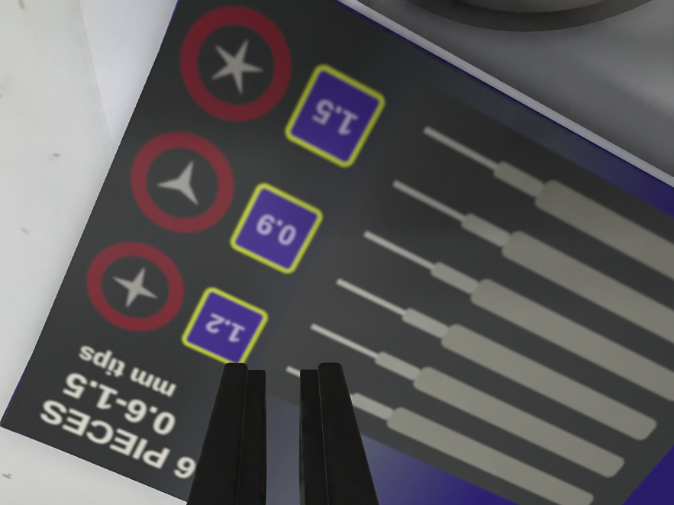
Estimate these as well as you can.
Q: Give the lateral move that would center the gripper on the surface at <506, 275>.
a) right by 2.1 inches
b) left by 2.1 inches
A: a
Q: Where's the surface at <188, 15> relative to you, gripper frame, all three ways?
a) left by 0.8 inches / down by 2.4 inches / forward by 2.4 inches
b) left by 0.8 inches / up by 2.4 inches / forward by 2.4 inches
c) right by 0.8 inches / down by 2.4 inches / forward by 2.4 inches
d) right by 0.8 inches / up by 2.4 inches / forward by 2.4 inches
A: b
Q: Relative to the gripper, how far over to the left or right is the surface at <625, 222>?
a) right by 3.2 inches
b) left by 3.2 inches
A: a
Q: According to the camera on the gripper, do we move up or down to point at the surface at <625, 222>?
a) up
b) down
A: a
Q: Report the depth value at the surface at <506, 275>.
a) 7.7 inches
b) 16.4 inches
A: a
